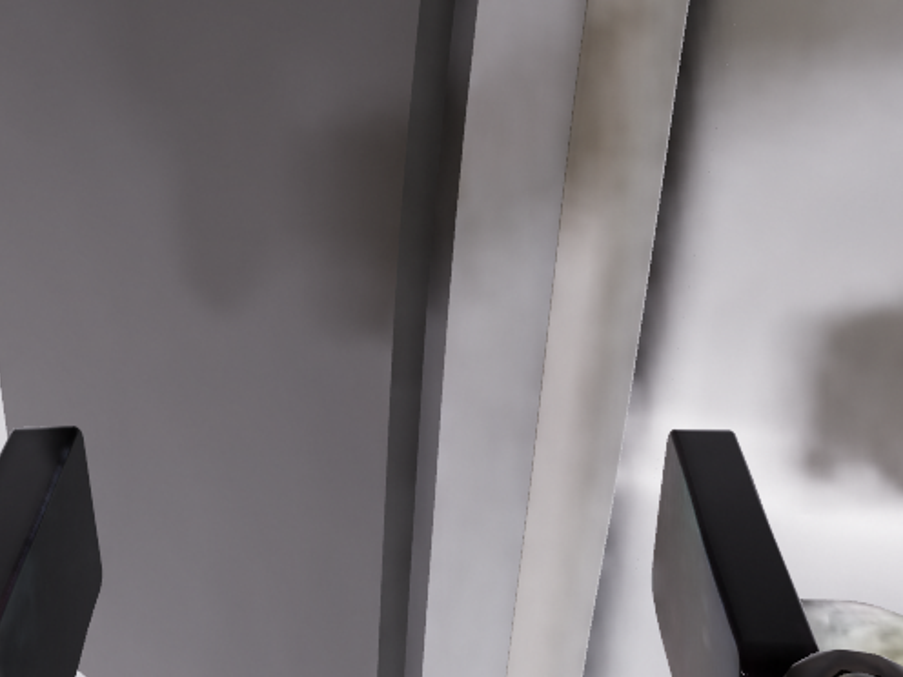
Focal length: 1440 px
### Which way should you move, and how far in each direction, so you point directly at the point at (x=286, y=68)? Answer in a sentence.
Depth aside, aligning with the point at (x=286, y=68) needs a move of 0.4 inches left and 1.6 inches up.

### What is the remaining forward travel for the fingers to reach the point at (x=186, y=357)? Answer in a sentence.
Measured along the approach axis, the fingertips are short of the point at (x=186, y=357) by 1.2 inches.

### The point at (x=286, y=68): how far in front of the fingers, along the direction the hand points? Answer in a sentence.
Along where the gripper points, the separation between its tips and the point at (x=286, y=68) is 0.6 inches.

